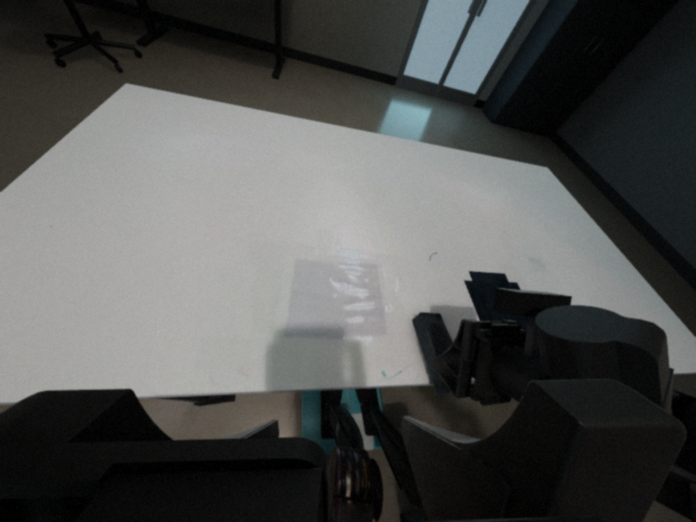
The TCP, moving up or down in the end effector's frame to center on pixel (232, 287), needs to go 20 millimeters down.
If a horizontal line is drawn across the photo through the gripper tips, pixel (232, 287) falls above it.
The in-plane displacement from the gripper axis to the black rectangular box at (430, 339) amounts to 146 millimeters right and 98 millimeters down.
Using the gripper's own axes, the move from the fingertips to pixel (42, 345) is 387 millimeters left, 55 millimeters down and 163 millimeters forward.
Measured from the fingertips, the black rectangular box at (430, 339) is 286 millimeters away.
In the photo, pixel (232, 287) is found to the left of the gripper.
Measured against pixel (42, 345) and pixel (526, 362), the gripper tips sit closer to pixel (526, 362).
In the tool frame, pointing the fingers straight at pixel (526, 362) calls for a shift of 199 millimeters right and 42 millimeters down.
